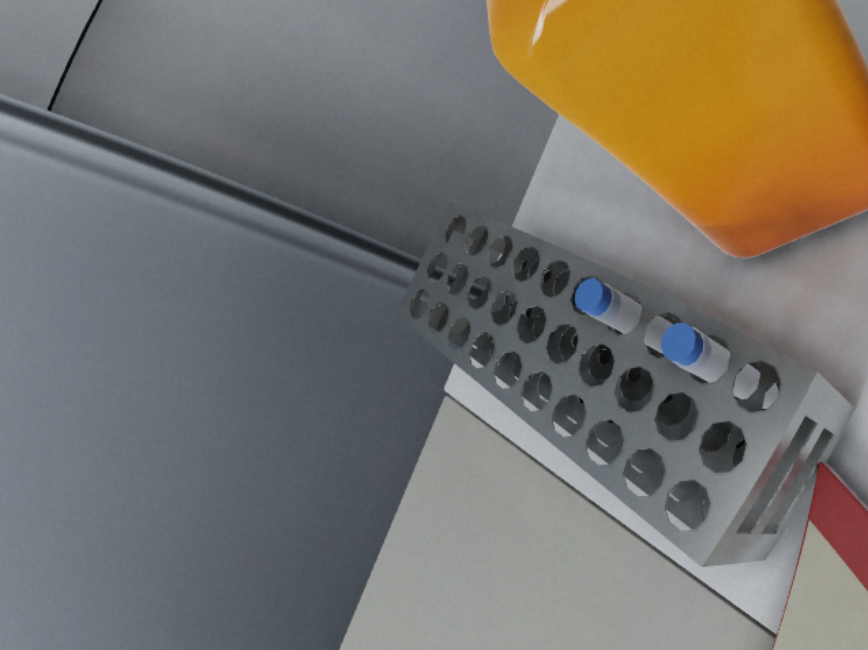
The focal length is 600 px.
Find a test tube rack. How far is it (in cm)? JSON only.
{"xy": [737, 496], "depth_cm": 20.8}
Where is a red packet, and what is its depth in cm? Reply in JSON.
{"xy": [834, 615], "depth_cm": 21.5}
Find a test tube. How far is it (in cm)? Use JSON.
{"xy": [626, 311], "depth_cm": 25.6}
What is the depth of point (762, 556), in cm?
25.4
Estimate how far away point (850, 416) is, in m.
0.24
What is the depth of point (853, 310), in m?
0.26
